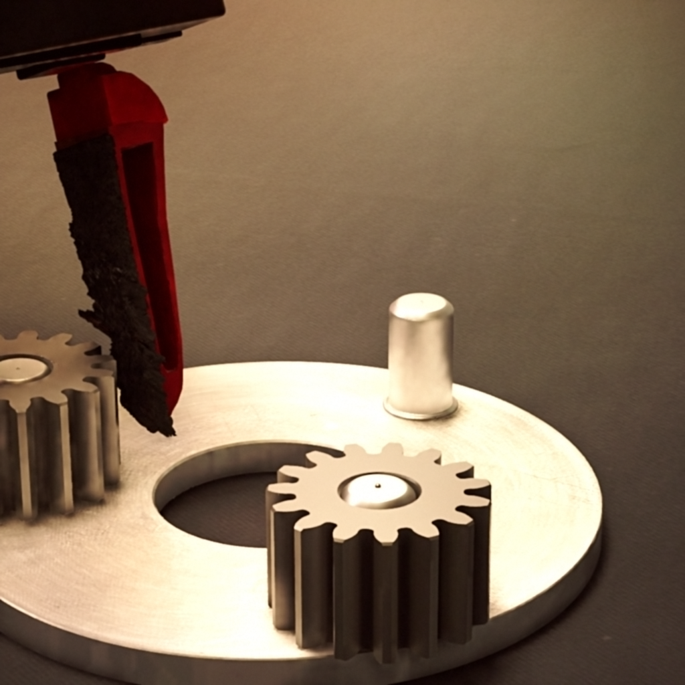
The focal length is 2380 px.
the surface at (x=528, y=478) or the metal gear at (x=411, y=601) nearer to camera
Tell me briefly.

the metal gear at (x=411, y=601)

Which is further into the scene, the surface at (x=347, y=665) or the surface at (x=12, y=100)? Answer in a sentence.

That would be the surface at (x=12, y=100).

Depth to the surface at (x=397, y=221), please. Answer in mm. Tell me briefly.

Approximately 675 millimetres.

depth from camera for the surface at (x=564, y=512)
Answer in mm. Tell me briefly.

Approximately 490 millimetres.

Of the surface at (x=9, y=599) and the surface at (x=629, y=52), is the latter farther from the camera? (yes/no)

Yes.

